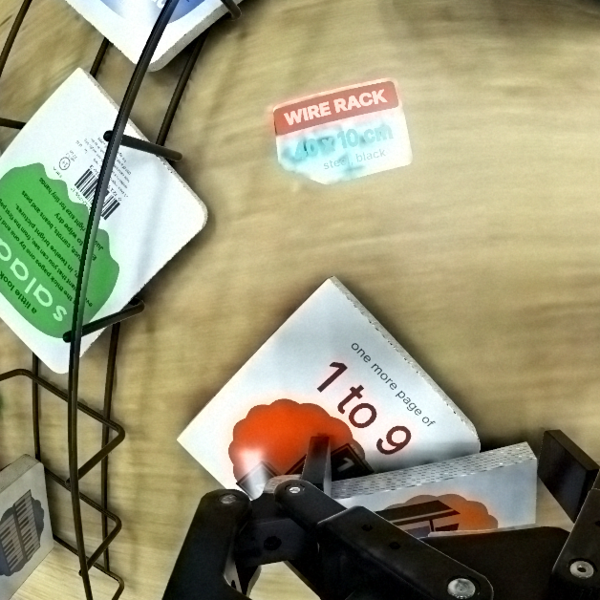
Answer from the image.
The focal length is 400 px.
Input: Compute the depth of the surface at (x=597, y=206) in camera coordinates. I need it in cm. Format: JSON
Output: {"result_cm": 12.4}
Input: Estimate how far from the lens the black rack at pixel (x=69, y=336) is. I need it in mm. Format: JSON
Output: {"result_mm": 125}
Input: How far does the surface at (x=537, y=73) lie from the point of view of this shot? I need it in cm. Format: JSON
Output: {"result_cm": 12.3}
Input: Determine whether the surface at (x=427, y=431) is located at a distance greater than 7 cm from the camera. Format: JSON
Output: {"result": true}
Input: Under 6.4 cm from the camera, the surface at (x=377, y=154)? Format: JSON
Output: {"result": false}
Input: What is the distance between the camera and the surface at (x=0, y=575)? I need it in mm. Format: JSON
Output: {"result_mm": 163}
